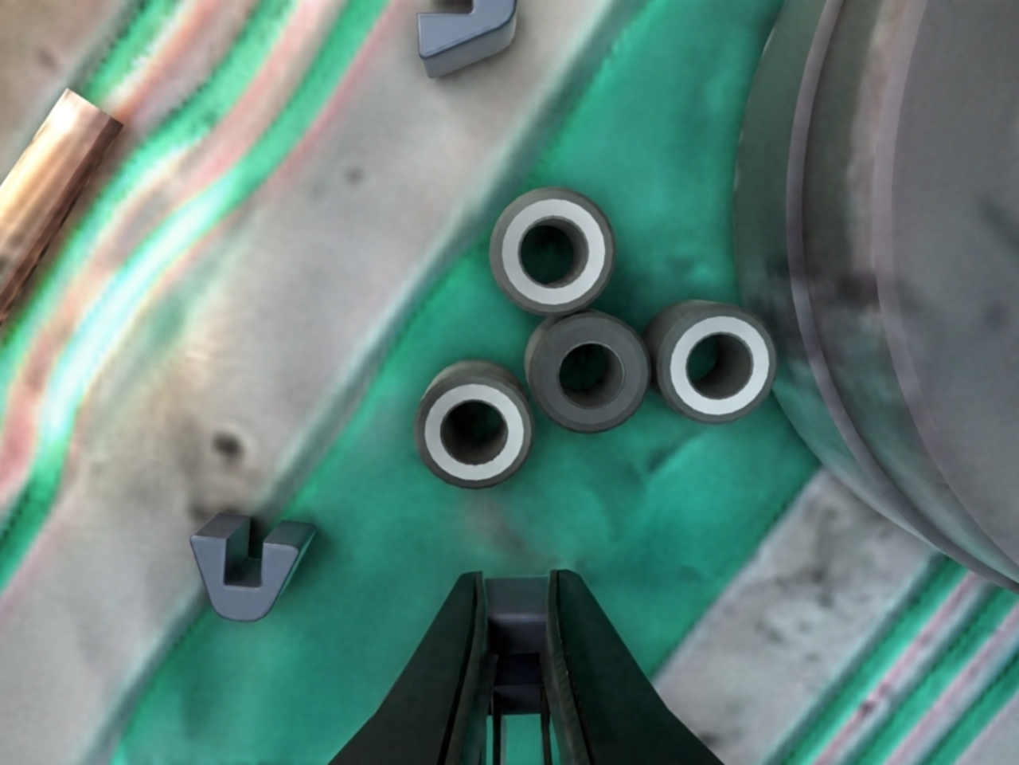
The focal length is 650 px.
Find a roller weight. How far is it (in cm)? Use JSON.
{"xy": [597, 249], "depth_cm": 9.5}
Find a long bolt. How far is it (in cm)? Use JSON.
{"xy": [25, 241], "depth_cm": 10.1}
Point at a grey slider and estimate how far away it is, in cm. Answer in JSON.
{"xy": [228, 533], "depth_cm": 10.7}
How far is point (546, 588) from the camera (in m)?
0.089
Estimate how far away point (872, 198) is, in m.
0.075
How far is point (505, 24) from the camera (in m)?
0.093
